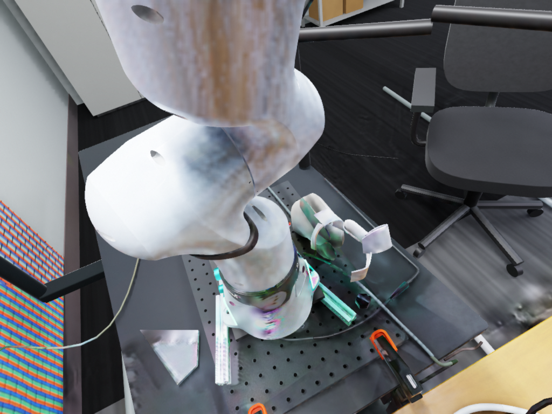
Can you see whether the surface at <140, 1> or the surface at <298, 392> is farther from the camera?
The surface at <298, 392> is the farther one.
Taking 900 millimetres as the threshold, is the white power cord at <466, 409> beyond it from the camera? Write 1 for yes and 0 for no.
0
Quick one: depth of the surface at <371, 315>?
I'd estimate 531 millimetres.
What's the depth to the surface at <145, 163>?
About 246 millimetres from the camera.
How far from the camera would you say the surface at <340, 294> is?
The surface at <340, 294> sits about 580 millimetres away.
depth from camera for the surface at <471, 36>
Maybe 1154 millimetres.
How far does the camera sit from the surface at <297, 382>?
496 millimetres from the camera.
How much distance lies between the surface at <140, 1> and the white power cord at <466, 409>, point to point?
It comes to 587 millimetres.
